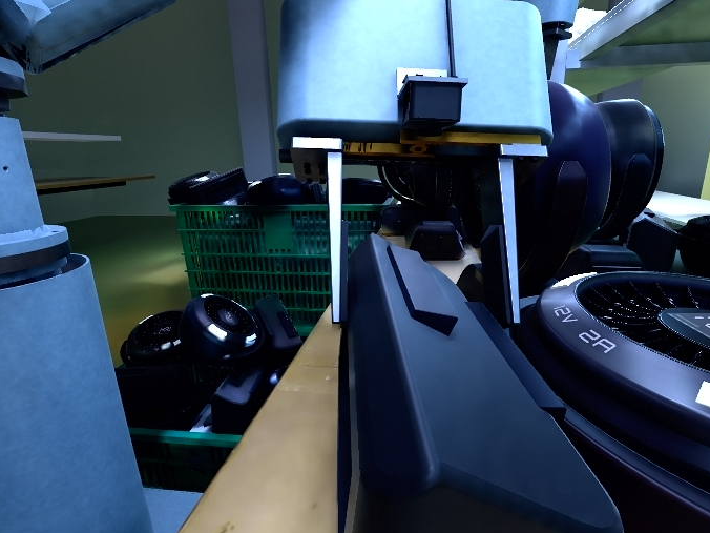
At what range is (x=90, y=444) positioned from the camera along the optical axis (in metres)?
0.417

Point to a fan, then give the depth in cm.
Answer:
(210, 325), 89.3 cm

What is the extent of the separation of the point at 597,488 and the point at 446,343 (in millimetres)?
62

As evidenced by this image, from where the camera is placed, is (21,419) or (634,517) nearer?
(634,517)

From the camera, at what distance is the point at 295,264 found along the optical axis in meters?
1.315

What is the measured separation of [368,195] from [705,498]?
1181mm

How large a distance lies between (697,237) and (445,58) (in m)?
0.726

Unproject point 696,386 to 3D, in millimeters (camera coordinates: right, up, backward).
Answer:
(122, -43, -141)

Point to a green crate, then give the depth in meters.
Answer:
[200, 446], 0.866 meters

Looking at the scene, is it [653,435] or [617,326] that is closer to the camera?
[653,435]

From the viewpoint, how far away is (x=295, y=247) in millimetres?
1300

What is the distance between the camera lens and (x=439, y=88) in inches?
7.14

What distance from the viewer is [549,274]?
1.145 feet

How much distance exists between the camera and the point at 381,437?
102 millimetres

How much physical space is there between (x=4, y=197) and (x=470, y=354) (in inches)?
16.32

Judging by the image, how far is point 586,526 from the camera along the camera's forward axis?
0.299 feet

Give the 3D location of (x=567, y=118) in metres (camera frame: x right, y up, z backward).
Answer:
(0.168, 0.117, -0.316)

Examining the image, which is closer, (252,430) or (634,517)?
(634,517)

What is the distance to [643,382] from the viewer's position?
0.149m
